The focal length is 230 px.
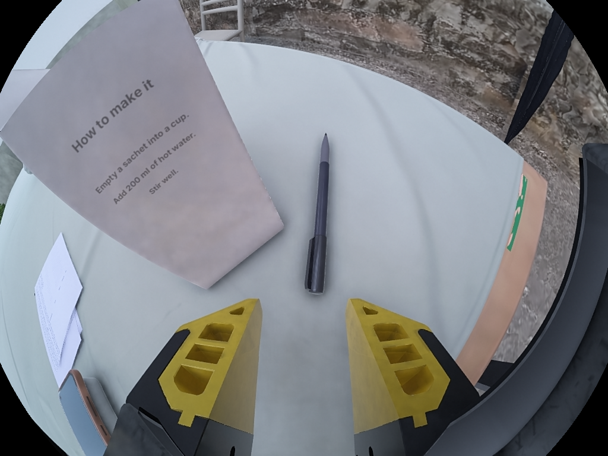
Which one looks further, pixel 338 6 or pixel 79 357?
pixel 338 6

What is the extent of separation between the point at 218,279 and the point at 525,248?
0.264 metres

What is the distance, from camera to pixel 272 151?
211mm

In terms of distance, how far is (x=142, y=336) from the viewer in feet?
0.500

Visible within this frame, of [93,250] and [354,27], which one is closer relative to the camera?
[93,250]

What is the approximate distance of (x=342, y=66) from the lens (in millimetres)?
274

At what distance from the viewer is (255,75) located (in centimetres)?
29.2

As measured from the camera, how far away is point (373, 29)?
75.3 centimetres

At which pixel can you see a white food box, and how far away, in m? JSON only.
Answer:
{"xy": [151, 177], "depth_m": 0.074}

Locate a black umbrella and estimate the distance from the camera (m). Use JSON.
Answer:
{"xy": [529, 105], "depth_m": 0.428}

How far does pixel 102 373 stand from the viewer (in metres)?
0.140

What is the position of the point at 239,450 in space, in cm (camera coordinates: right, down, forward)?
(-2.3, 7.9, 5.2)

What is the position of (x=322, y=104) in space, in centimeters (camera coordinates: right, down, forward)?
(2.1, -14.1, 23.5)

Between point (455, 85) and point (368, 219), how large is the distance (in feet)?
3.353

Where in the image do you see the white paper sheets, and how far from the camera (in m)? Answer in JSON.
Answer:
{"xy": [62, 312], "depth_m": 0.174}

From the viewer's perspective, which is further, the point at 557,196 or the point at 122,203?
the point at 557,196

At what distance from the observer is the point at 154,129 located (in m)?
0.062

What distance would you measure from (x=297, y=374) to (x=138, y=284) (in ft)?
0.544

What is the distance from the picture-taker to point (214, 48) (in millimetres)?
406

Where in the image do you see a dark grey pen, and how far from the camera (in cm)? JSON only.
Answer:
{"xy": [317, 243], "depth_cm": 15.5}

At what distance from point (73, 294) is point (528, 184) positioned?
559mm
